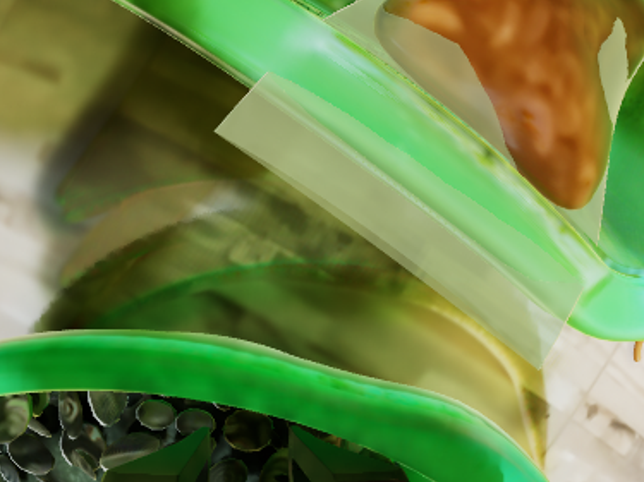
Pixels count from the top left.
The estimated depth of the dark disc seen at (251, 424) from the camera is 0.19 m.
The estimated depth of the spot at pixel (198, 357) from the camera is 0.10 m.
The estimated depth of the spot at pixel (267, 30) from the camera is 0.13 m.
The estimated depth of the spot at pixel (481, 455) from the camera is 0.11 m.
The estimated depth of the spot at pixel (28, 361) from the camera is 0.10 m.
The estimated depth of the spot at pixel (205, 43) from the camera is 0.13 m.
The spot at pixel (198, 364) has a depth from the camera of 0.10 m.
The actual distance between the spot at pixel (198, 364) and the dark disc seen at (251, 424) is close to 0.10 m.
